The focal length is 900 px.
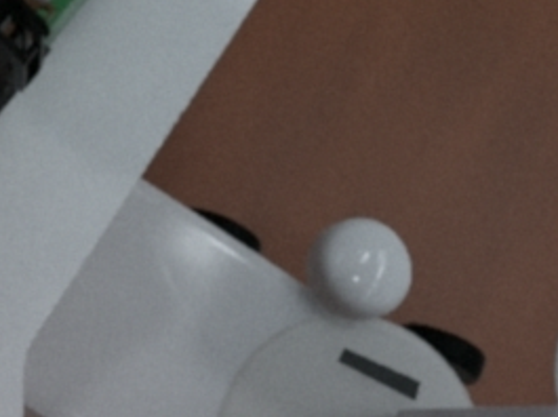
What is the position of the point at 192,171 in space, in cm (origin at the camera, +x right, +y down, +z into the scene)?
(-13.6, -5.7, 139.5)

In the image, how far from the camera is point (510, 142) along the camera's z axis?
5.207ft

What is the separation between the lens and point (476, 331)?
148.6 cm

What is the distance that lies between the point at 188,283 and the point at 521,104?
32.43 inches

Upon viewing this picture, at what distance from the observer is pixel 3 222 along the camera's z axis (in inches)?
22.13

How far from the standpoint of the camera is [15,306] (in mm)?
553

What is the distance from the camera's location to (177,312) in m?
1.013

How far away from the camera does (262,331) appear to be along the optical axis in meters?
1.039

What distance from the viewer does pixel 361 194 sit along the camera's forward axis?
58.16 inches

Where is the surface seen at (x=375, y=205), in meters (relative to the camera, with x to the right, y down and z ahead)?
(0.152, -0.006, 1.481)

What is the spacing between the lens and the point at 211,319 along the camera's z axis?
1024 mm

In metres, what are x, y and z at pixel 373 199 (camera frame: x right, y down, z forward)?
(0.149, -0.016, 1.483)

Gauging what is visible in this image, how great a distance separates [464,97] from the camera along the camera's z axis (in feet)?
5.181
